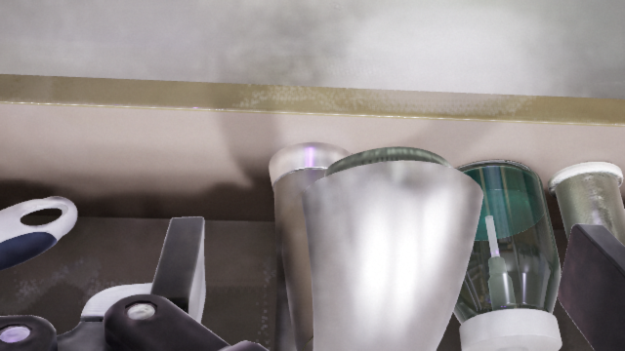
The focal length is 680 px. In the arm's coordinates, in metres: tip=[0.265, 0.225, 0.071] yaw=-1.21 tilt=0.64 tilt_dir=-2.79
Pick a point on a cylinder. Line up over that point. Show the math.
Cylinder: at (294, 161)
Where the gripper would land: (374, 180)
Gap right in the picture ~ -0.010 m
Gap up in the picture ~ -0.194 m (as if seen from straight overhead; perspective puts the point's pixel above the landing spot)
Picture right, in the arm's axes = (cos(yaw), sin(yaw)) = (cos(-1.21), sin(-1.21)) = (0.353, -0.936)
Picture up, in the arm's axes = (-sin(yaw), cos(yaw)) = (0.936, 0.353)
Move = gap right * picture right + gap up * picture up = -0.010 * (0.353, -0.936) + (-0.194) * (0.936, 0.353) = (-0.185, -0.059) m
New position = tip + move = (0.265, 0.225) + (-0.185, -0.059) = (0.080, 0.166) m
Distance to move = sqrt((-0.185)**2 + (-0.059)**2) = 0.194 m
Lined up before the move (within 0.02 m)? 0.194 >= 0.02, so no
